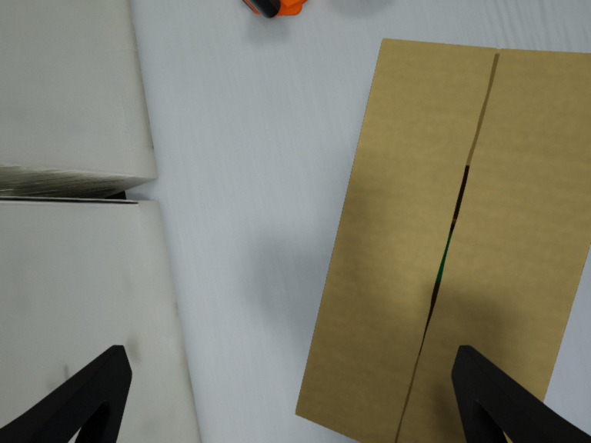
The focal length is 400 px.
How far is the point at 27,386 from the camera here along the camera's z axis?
257mm

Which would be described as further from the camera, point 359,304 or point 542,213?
point 359,304

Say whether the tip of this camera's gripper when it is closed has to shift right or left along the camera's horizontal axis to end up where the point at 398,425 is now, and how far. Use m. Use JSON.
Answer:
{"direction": "right", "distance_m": 0.051}

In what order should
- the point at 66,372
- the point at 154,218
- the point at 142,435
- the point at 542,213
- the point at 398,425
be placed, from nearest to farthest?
the point at 542,213
the point at 398,425
the point at 66,372
the point at 142,435
the point at 154,218

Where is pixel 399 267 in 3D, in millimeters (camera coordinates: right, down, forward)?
(50, 22, 191)

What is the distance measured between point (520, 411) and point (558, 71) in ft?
0.469

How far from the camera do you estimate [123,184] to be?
0.395 m

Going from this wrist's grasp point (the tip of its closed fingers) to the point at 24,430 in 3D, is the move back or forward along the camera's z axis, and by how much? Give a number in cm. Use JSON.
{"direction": "back", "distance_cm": 4.1}

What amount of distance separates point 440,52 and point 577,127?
2.57 inches

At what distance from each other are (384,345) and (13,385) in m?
0.231

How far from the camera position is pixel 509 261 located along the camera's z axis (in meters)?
0.172

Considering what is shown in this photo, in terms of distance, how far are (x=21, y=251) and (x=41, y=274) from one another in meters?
0.021

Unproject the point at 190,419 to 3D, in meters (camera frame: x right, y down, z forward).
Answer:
(-0.100, 0.188, 0.379)

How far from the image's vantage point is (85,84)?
1.131ft

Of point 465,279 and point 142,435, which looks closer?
point 465,279

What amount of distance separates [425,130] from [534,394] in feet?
0.405

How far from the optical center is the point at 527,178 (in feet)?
0.557

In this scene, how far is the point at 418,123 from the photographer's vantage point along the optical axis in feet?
0.612

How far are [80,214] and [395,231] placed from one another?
0.256 metres

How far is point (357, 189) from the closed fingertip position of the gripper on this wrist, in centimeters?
10.0

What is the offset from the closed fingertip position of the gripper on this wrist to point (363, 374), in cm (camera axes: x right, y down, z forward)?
(3.5, 3.4, 7.6)

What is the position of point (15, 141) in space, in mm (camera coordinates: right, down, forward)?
(-197, -57, 281)

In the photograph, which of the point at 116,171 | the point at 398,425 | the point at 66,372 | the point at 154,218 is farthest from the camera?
the point at 154,218

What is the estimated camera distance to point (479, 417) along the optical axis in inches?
4.25

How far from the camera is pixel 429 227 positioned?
0.186 m

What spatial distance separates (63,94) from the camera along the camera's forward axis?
32.3cm
